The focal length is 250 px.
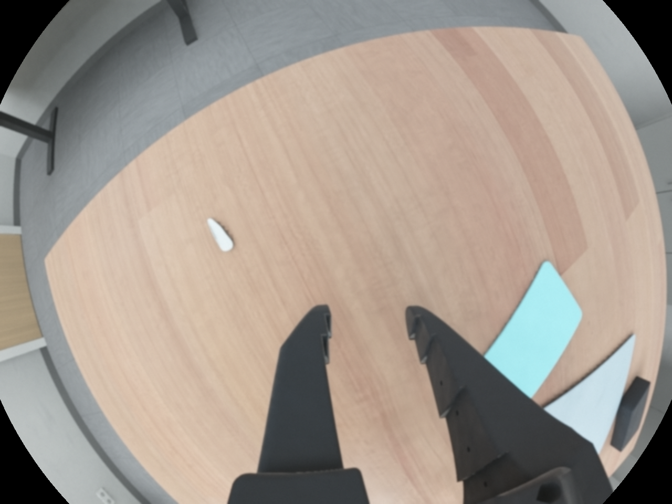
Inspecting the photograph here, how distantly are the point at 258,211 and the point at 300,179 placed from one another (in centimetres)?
2.7

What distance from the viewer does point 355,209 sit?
0.124 metres

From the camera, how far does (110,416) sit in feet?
0.408

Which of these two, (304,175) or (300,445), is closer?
(300,445)

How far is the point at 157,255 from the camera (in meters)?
0.123

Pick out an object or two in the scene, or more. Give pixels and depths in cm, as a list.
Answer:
- light cyan rectangle [546, 313]: 12.2 cm
- small white scrap [217, 230]: 12.1 cm

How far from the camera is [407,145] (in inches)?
4.86

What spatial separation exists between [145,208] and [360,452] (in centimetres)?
20.4

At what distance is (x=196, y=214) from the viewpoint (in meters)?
0.123

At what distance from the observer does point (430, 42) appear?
0.123 meters

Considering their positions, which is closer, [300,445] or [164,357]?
[300,445]

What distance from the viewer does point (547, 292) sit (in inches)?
4.80

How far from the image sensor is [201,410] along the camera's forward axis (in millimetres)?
124

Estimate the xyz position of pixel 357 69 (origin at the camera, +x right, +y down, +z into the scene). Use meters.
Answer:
(0.013, -0.109, 0.123)

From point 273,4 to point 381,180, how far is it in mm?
1521

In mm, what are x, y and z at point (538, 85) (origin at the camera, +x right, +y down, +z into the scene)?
(161, -132, 123)

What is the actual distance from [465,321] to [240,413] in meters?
0.143

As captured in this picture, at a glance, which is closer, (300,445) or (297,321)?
(300,445)
